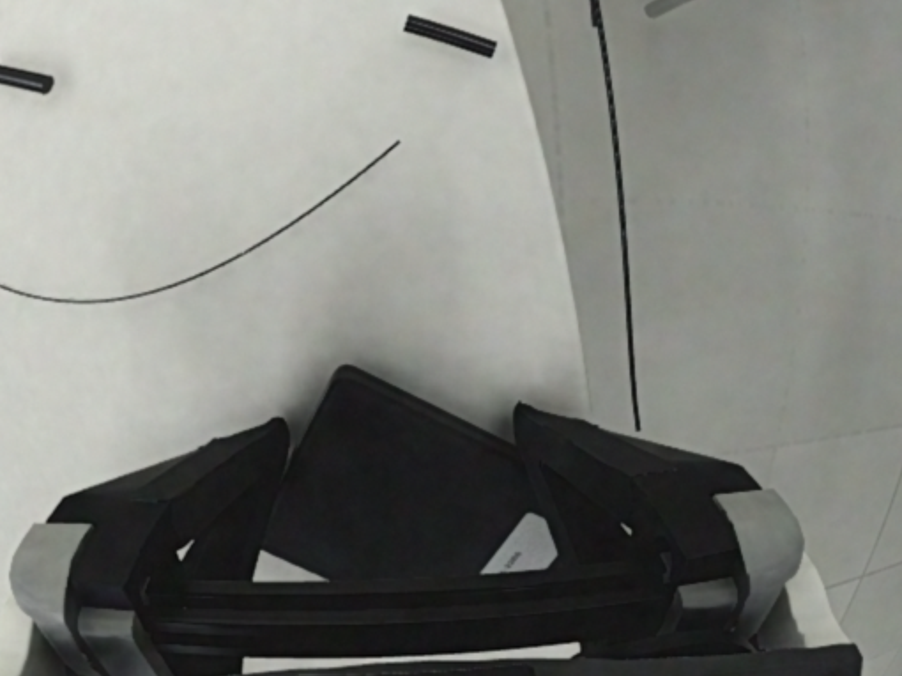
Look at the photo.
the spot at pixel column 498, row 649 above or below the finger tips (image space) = Below.
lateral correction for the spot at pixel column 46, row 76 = Left.
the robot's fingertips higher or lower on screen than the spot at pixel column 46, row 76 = Lower.
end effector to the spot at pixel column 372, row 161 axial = 1.4cm.
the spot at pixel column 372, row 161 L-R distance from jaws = Left: 0.6cm.
